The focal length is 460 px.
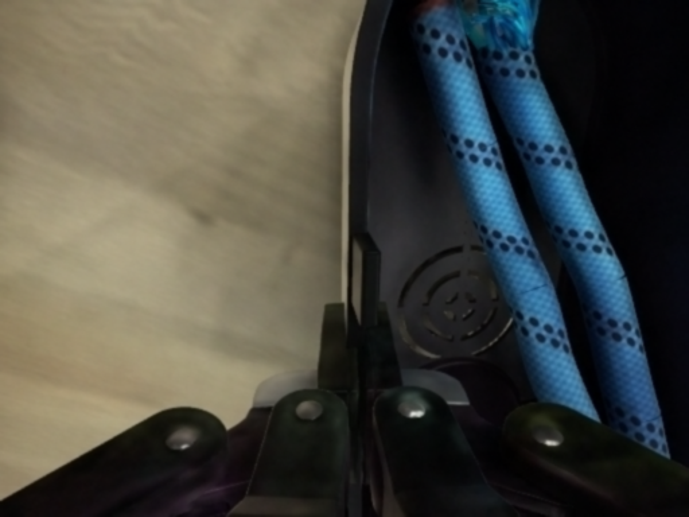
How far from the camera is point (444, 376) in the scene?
3.46 inches

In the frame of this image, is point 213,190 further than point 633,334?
Yes

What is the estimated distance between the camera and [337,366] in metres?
0.09

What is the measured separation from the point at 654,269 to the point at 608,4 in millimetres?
73

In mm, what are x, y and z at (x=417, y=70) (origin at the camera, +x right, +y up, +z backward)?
(20, 52, -129)

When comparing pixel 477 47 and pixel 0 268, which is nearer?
pixel 477 47

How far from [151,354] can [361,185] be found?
0.13 m

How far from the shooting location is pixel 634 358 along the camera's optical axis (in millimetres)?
122

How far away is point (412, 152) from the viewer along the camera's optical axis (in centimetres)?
13.7

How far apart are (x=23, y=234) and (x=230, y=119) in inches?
3.08

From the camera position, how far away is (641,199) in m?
0.13

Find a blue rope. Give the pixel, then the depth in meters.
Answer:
(621, 361), 0.123 meters

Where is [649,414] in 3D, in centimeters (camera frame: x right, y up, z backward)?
(8.0, -4.1, -12.1)

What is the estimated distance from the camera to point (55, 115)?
0.14 m

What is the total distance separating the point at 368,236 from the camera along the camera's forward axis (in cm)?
8.3

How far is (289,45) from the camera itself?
0.464ft

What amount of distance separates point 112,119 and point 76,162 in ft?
0.06

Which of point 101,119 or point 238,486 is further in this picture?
point 101,119
